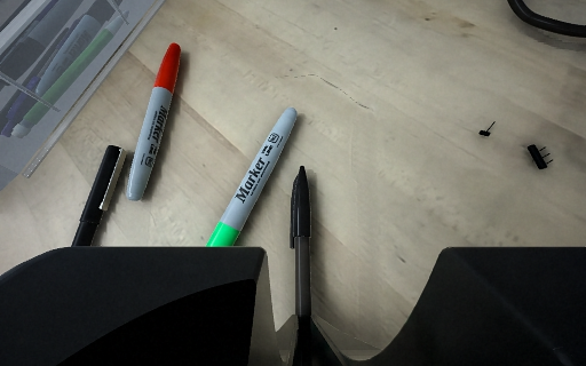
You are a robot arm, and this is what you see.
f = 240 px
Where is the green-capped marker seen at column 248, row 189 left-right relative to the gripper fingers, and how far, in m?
Approximately 0.031 m to the left.

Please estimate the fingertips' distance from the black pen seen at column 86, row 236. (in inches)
Distance is 5.7 in.

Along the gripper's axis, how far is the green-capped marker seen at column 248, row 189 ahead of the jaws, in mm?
Roughly 48 mm.

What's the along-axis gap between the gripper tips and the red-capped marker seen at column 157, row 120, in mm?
Looks like 96 mm.

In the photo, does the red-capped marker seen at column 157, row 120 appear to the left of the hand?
yes

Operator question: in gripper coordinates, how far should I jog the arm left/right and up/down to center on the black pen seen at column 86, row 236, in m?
Shift 0.136 m to the left and 0.017 m up.

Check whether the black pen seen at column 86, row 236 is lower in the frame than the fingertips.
No.

